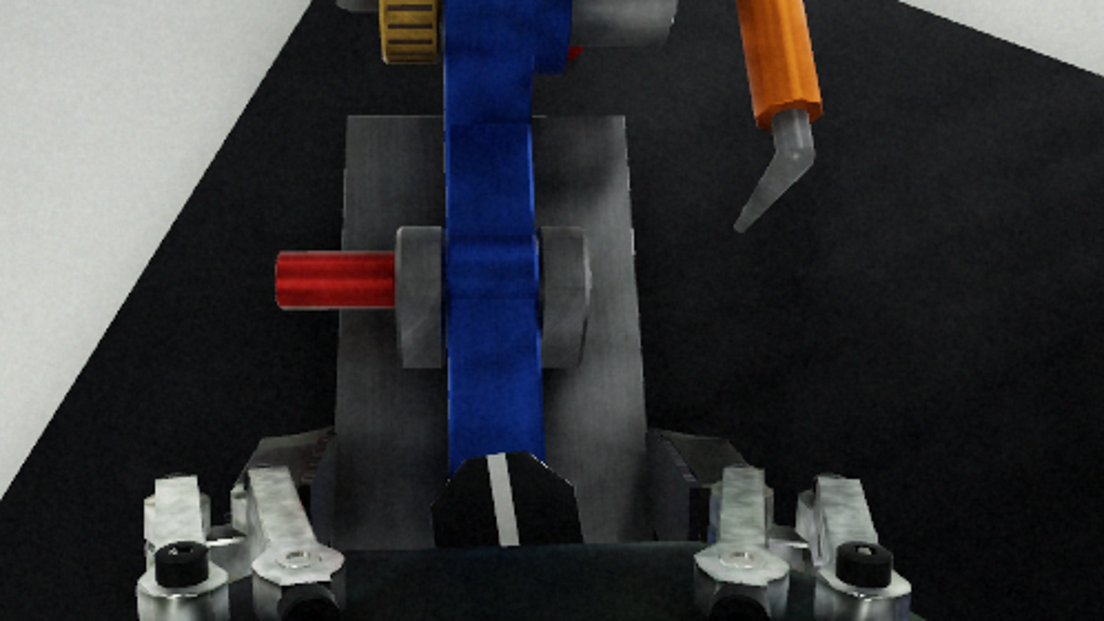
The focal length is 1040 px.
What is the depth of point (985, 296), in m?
0.256
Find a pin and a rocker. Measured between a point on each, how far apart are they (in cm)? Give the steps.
Pin: at (364, 291), depth ≈ 20.8 cm
Rocker: at (497, 273), depth ≈ 20.4 cm
Offset in the image plane ≈ 2.7 cm
Depth offset = 20.8 - 20.4 = 0.4 cm
Straight-line distance = √(offset in the image plane² + depth offset²) = √(2.7² + 0.4²) = 2.7 cm
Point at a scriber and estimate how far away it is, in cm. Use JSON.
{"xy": [777, 89], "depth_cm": 14.3}
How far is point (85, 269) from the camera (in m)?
0.282
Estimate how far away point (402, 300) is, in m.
0.204
